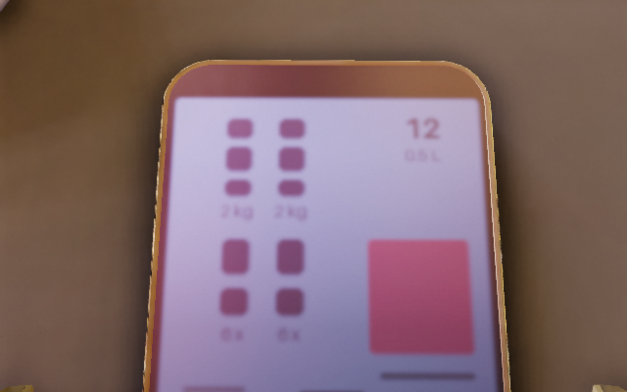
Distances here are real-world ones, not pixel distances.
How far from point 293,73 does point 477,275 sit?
64 millimetres

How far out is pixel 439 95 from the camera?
17.5 centimetres

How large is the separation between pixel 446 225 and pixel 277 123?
4.5 centimetres

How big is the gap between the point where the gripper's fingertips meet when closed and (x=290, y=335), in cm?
0.9

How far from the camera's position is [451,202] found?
0.551 feet

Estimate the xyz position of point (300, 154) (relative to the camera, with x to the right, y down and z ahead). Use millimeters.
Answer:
(-3, -10, 171)

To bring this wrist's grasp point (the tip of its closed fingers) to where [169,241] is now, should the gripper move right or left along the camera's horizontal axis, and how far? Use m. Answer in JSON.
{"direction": "left", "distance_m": 0.032}

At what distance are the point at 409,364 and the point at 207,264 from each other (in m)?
0.049

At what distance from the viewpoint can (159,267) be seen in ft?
0.537

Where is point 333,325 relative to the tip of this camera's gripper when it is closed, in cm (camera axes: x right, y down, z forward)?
(0.4, -0.9, 0.2)

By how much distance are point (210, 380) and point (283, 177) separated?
0.156 ft

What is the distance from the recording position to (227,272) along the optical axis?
16.3cm

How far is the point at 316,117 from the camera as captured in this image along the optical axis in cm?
17.4

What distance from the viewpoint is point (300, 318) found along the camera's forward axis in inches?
6.31

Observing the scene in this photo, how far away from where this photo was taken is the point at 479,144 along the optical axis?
172mm

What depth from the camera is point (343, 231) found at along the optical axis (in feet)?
0.544

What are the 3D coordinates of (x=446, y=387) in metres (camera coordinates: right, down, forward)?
(0.028, 0.040, 0.156)

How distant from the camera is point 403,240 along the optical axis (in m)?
0.165

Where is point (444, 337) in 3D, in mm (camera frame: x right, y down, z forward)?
(28, 30, 159)
